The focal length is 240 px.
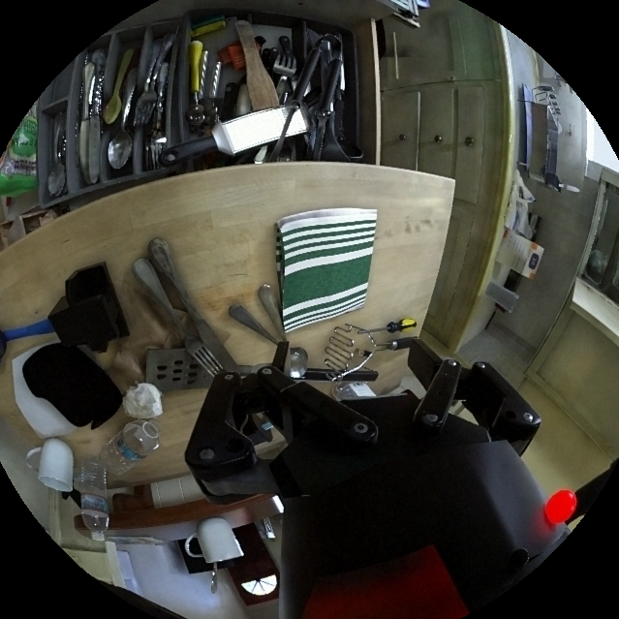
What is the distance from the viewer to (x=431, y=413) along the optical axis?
0.072 metres

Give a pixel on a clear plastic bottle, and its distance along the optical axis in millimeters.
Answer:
[142, 445], 280 millimeters

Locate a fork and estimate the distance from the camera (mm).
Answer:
[151, 95], 207 mm

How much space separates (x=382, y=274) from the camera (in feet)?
1.357

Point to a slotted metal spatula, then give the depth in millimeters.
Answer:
(152, 359), 264 millimeters

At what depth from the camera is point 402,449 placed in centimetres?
6.5

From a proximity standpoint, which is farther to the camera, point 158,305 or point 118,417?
point 118,417

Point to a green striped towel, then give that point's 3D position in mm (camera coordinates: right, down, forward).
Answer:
(307, 280), at (-3, -40, 327)

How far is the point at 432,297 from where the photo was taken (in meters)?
0.994

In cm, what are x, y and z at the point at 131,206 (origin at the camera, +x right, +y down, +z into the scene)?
(-18.9, -10.9, 18.5)

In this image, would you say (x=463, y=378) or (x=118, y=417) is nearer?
(x=463, y=378)

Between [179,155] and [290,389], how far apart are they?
337 millimetres

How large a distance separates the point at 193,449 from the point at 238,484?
0.019m

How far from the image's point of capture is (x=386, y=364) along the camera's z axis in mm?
607

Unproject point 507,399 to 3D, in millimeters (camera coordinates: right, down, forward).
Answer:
(89, 40, 75)

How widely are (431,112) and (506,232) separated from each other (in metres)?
0.562

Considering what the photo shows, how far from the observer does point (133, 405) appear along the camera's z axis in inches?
10.23

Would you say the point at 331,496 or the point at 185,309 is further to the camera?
the point at 185,309

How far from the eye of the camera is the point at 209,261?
0.262 m

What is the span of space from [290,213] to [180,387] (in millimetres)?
301

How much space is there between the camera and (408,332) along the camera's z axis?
574 millimetres
